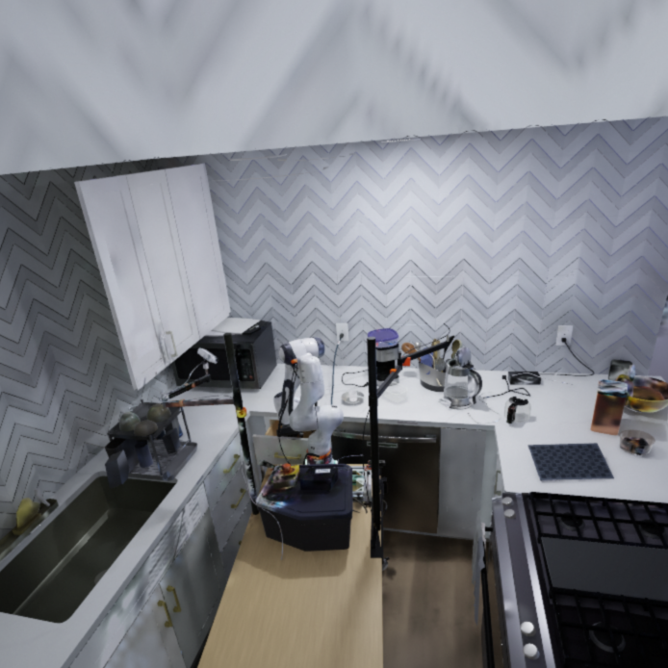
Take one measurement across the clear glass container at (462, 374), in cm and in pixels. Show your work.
Real size ≈ 32.1 cm
Endpoints: (462, 347), (462, 405)
Size in the image = 405 - 347 = 58 px
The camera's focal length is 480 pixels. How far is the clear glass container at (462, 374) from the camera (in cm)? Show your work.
Distance from the camera = focal length × real size / size in the image = 480 × 32.1 / 58 = 265.7 cm
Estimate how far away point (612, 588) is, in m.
1.512
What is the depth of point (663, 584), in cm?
151.1
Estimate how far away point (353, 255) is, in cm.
287.1
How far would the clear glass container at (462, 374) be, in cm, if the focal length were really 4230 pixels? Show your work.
Distance from the camera = focal length × real size / size in the image = 4230 × 32.1 / 58 = 2341.1 cm
